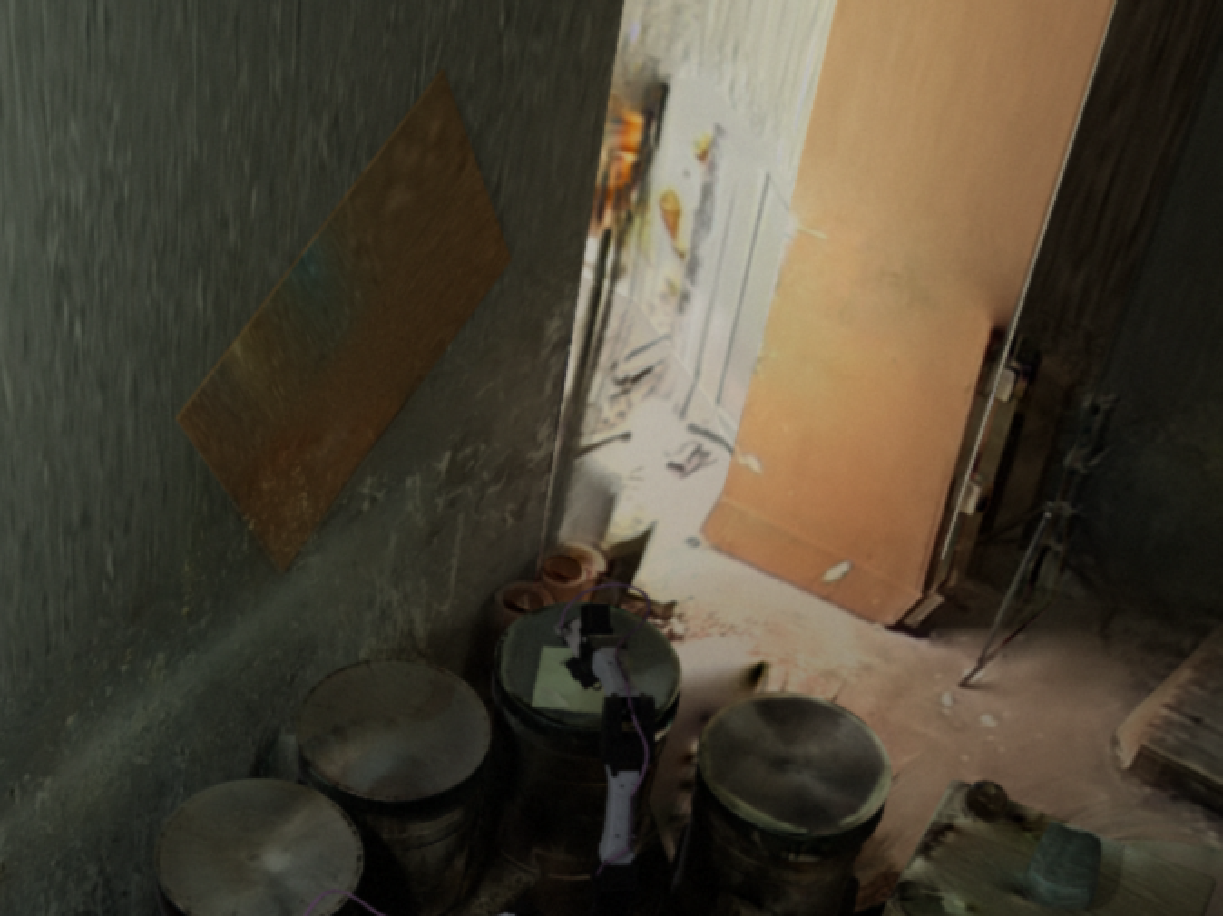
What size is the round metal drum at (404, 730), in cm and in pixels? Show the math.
True size ≈ 38.0 cm
Edge pixels: (296, 730), (489, 730)
Size in the image = 489 − 296 = 193 px
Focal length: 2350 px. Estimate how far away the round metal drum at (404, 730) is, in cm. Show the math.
Distance from the camera = focal length × true size ÷ size in the image = 2350 × 38.0 ÷ 193 = 462.7 cm
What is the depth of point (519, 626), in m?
4.875
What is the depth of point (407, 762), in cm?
456.2
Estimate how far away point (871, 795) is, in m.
4.611
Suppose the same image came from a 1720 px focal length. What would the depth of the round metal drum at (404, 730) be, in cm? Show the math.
Distance from the camera = focal length × true size ÷ size in the image = 1720 × 38.0 ÷ 193 = 338.7 cm
